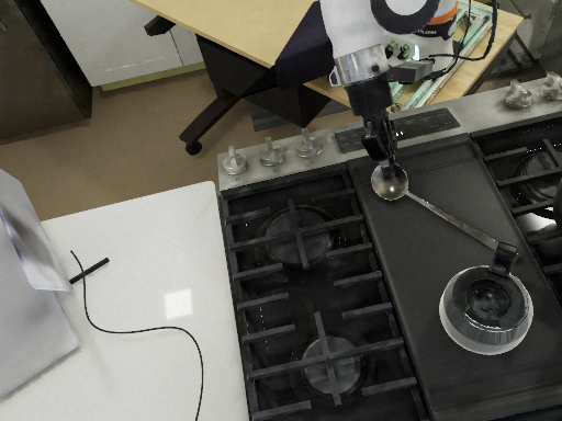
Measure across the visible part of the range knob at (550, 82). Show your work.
Real span ≈ 5.7 cm
Endpoints: (550, 72), (550, 99)
Span in the image = 99 − 72 = 27 px
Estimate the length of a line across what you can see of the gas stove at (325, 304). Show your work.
Real span ≈ 24.8 cm
Endpoints: (239, 325), (386, 291)
Span in the image = √((386 − 239)² + (325 − 291)²) = 151 px
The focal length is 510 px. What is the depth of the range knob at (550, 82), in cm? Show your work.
Depth = focal length × real span / span in the image = 510 × 5.7 / 27 = 107.7 cm
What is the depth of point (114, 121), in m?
2.521
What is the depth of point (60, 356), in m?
0.879
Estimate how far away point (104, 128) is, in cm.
250.1
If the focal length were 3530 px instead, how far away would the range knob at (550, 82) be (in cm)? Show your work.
Depth = focal length × real span / span in the image = 3530 × 5.7 / 27 = 745.2 cm
